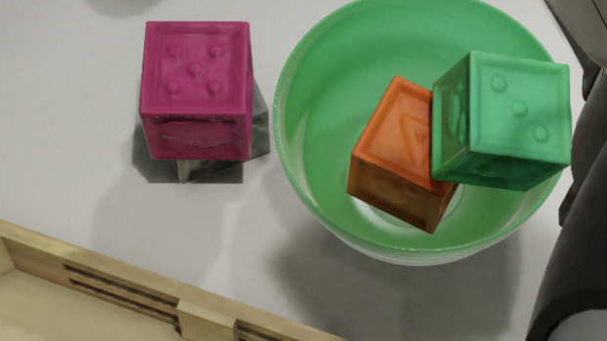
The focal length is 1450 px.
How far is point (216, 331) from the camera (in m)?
0.74
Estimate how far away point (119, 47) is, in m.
0.86
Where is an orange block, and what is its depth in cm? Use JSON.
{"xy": [379, 178], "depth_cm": 77.3}
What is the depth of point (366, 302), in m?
0.79
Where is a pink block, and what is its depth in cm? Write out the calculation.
Location: (192, 108)
Opposite edges: (195, 21), (195, 159)
Size in pixels = 159 - 21 = 138 px
True size: about 7.4 cm
Depth = focal length * true size / size in pixels = 1450 * 7.4 / 138 = 77.8 cm
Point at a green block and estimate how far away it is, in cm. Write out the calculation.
Location: (507, 105)
Opposite edges: (431, 121), (570, 121)
Size in pixels = 570 - 431 = 139 px
True size: about 7.5 cm
Depth = focal length * true size / size in pixels = 1450 * 7.5 / 139 = 78.2 cm
